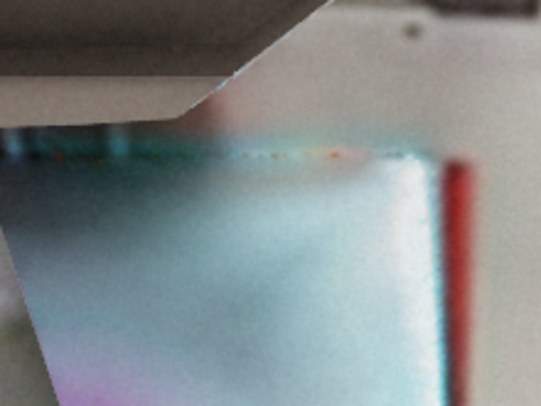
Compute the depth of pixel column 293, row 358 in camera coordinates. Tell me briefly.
About 159 millimetres from the camera.
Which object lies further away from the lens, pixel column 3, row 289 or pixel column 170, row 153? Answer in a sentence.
My answer is pixel column 3, row 289.
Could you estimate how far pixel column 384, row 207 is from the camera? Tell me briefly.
144 millimetres.
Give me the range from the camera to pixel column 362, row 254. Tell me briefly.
Maybe 148 millimetres.
